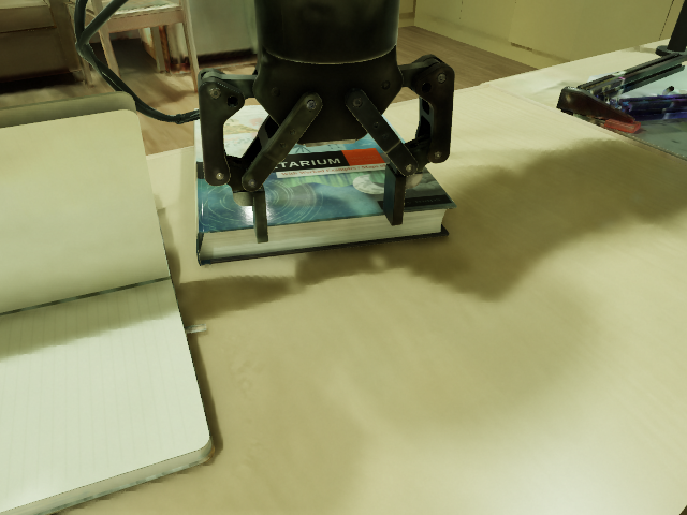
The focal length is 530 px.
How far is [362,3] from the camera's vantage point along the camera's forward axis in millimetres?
240

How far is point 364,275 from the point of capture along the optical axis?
0.383 metres

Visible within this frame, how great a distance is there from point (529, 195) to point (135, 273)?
1.128ft

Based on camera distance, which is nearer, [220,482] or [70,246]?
[220,482]

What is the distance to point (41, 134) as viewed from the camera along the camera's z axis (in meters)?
0.237

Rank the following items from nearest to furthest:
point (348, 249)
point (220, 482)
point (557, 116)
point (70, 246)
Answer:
point (220, 482)
point (70, 246)
point (348, 249)
point (557, 116)

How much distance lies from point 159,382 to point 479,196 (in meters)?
0.322

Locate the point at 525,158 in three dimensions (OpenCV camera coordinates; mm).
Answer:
(189, -103, 548)

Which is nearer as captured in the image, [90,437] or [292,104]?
[90,437]

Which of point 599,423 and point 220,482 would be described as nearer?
point 220,482

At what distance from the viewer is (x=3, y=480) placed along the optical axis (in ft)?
0.777

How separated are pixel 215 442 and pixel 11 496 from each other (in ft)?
0.295

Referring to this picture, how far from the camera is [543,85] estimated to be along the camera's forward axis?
0.858 metres

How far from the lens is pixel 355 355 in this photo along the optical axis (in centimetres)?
31.9

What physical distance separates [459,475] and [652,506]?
0.290 feet

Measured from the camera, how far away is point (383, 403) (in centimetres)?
29.0

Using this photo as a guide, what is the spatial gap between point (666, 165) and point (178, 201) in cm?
48.4

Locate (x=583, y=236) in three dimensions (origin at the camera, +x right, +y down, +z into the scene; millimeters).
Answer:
(196, -17, 431)

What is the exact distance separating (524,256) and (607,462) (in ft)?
0.575

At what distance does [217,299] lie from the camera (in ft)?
1.171

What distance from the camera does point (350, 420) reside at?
281mm

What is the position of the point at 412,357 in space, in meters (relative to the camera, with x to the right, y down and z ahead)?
(0.042, 0.061, 0.318)

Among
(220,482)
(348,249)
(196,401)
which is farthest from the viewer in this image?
(348,249)
